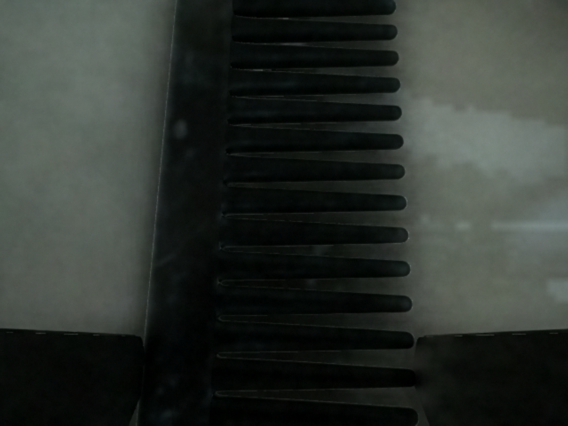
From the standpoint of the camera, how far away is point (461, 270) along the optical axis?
0.345 feet

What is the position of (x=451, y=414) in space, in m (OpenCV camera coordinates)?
(0.029, 0.035, 0.067)

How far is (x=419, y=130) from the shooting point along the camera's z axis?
115 mm

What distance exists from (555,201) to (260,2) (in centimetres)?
9.9

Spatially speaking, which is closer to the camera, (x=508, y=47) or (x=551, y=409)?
(x=551, y=409)

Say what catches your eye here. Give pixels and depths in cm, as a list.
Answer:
- black comb (177, 306): 8.7 cm

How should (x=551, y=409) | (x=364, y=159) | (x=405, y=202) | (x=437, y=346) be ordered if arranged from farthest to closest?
1. (x=364, y=159)
2. (x=405, y=202)
3. (x=437, y=346)
4. (x=551, y=409)

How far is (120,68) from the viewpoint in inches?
4.40

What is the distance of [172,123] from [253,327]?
2.11 inches

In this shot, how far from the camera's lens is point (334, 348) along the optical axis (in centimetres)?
8.6

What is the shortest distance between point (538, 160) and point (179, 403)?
0.377 ft

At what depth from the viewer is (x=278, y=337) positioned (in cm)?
8.6

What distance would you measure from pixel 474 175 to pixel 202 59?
0.271ft

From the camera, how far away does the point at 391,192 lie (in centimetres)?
11.1

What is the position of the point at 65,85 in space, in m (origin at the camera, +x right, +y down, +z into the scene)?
(-0.061, -0.035, 0.106)

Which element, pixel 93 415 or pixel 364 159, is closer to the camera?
pixel 93 415

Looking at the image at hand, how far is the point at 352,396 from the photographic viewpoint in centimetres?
9.8

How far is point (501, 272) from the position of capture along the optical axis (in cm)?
10.4
